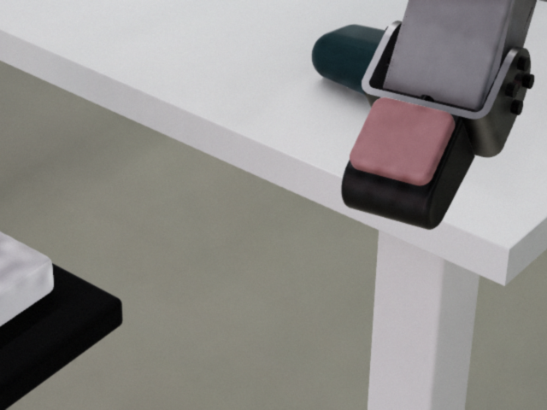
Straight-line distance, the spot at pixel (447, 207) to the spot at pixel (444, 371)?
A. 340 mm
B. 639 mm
B. 639 mm
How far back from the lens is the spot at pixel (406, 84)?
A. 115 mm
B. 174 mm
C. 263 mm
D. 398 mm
D. 398 mm
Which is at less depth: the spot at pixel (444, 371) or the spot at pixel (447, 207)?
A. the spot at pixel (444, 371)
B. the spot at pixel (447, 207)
B. the spot at pixel (447, 207)
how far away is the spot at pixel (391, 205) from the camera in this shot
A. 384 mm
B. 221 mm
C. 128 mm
A. 384 mm
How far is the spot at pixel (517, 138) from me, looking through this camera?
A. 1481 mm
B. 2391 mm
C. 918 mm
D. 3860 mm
C. 918 mm
